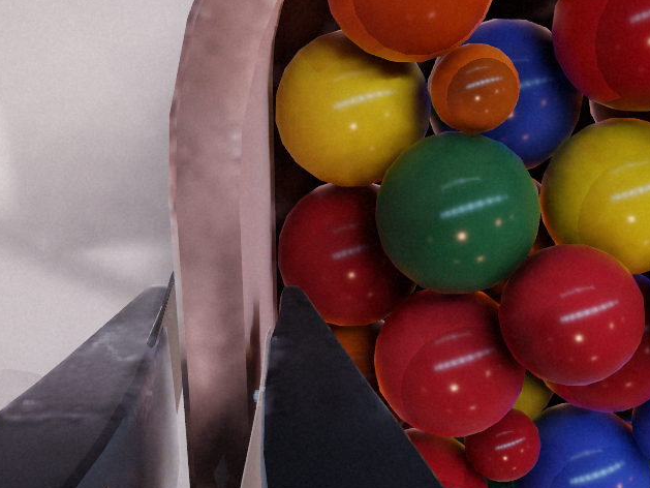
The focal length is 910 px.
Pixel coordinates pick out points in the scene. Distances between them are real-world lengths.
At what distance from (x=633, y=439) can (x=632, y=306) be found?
0.030 m

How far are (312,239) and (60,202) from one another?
61 millimetres

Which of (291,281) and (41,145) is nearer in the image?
(291,281)

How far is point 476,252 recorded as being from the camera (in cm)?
9.0

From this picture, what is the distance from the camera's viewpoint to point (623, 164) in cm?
9.3

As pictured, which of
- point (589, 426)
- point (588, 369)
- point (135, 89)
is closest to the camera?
point (588, 369)

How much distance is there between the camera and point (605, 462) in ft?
0.354

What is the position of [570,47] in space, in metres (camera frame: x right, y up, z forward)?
(0.025, 0.020, 0.091)

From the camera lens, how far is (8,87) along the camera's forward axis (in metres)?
0.139

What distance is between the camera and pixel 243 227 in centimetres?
6.9

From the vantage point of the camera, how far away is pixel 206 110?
0.063 meters

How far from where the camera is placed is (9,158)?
5.64 inches

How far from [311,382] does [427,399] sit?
3.7cm

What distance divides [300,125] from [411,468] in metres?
0.052

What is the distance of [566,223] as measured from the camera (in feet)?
0.318

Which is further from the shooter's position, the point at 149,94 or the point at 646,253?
the point at 149,94

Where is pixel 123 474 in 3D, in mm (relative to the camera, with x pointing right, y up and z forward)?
(-13, -15, 59)
